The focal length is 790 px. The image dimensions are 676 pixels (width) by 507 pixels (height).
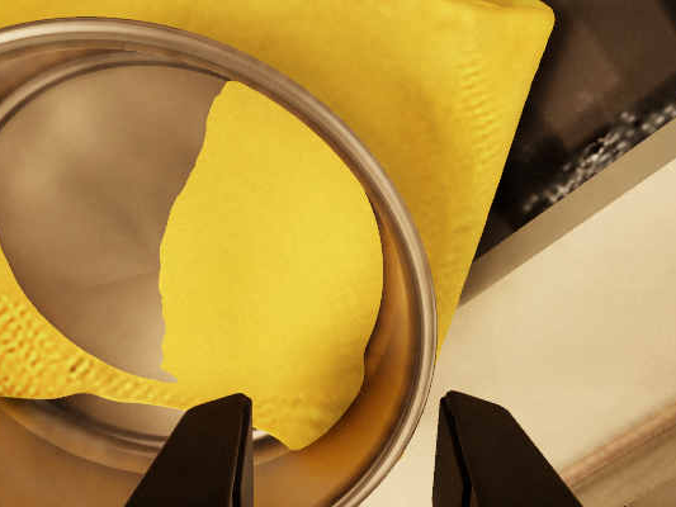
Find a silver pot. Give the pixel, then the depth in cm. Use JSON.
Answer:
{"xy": [91, 181], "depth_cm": 14.4}

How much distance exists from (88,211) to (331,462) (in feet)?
0.213

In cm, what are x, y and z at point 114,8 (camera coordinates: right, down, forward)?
(-3.8, -4.1, 13.3)

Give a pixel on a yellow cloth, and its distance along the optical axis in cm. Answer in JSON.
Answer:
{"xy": [266, 218], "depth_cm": 14.6}

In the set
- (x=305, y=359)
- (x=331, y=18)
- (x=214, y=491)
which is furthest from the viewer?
(x=305, y=359)

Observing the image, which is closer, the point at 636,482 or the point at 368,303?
the point at 368,303

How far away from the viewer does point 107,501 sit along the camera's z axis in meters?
0.154

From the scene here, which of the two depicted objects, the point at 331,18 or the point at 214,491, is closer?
the point at 214,491

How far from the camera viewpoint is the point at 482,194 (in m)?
0.140

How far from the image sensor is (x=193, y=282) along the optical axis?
0.152m

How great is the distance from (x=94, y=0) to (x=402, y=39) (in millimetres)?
52

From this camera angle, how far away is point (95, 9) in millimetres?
133

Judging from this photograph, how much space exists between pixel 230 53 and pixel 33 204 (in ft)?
0.198

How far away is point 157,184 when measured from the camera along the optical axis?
0.144 meters

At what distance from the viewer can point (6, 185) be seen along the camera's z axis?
145 mm

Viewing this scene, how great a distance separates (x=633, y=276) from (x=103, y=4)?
11.4 centimetres

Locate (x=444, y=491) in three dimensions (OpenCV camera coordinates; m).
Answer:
(0.017, 0.038, 0.126)

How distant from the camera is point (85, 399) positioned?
16.3cm

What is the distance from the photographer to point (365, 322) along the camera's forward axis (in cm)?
15.3
